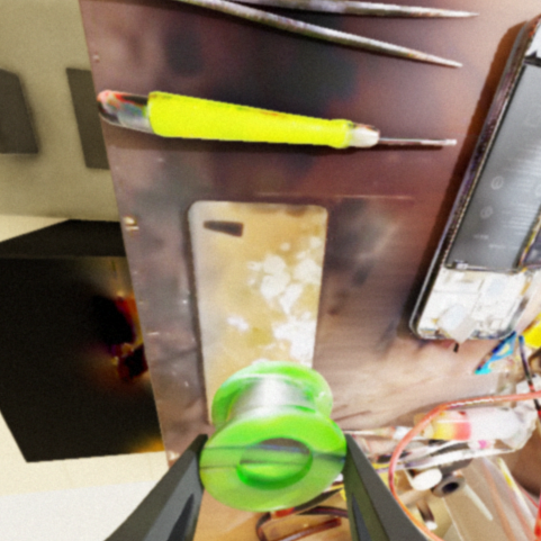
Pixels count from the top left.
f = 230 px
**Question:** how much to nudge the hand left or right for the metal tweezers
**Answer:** right: 0.9 inches

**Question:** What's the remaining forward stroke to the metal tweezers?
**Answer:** 1.6 inches

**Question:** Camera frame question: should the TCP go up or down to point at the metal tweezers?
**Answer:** up

